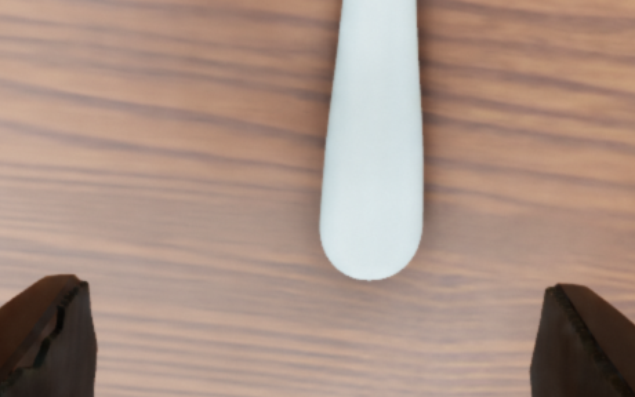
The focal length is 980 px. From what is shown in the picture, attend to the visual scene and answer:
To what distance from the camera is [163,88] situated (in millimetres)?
203

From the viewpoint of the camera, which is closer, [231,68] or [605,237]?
[231,68]

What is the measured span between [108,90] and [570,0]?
96mm

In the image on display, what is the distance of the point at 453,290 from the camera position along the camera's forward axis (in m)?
0.228

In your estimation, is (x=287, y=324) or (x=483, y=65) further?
(x=287, y=324)

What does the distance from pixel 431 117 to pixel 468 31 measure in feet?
0.068

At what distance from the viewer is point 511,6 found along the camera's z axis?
194 mm

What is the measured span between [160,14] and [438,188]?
0.070 metres

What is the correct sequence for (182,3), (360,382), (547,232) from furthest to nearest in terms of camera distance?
(360,382) → (547,232) → (182,3)

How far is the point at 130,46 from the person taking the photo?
7.81 inches

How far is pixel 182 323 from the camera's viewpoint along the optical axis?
0.761 ft

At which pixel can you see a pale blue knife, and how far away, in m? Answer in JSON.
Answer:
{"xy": [374, 243], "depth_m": 0.210}

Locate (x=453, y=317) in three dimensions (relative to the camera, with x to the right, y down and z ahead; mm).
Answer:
(32, 28, 232)

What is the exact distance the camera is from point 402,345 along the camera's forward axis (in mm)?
235

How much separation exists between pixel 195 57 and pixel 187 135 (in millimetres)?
18

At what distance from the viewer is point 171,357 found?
23.7 cm

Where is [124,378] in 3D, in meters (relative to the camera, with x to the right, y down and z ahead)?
(-0.046, 0.043, 0.240)

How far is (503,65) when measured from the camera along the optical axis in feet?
0.658
